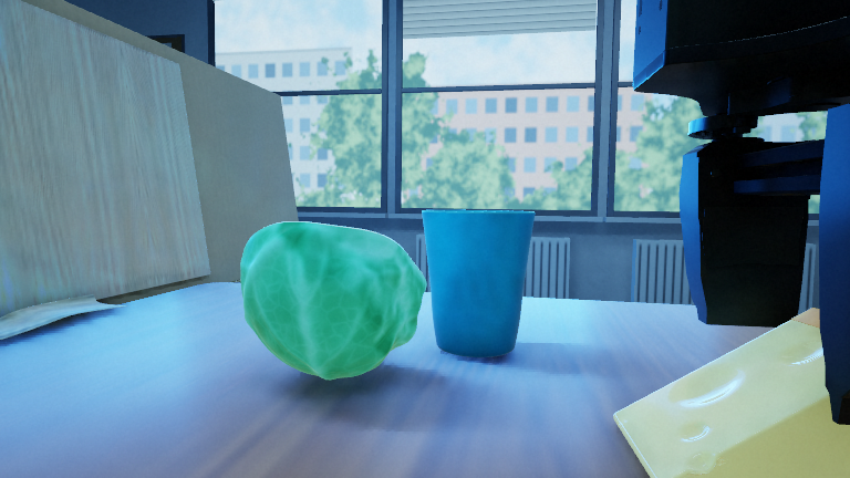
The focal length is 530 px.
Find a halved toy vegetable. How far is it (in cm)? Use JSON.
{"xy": [351, 320], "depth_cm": 14.2}
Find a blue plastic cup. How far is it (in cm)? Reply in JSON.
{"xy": [472, 278], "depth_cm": 18.9}
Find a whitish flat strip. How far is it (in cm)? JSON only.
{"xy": [16, 326], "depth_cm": 22.0}
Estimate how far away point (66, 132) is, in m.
0.27
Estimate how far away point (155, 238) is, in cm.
32.9
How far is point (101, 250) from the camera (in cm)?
28.6
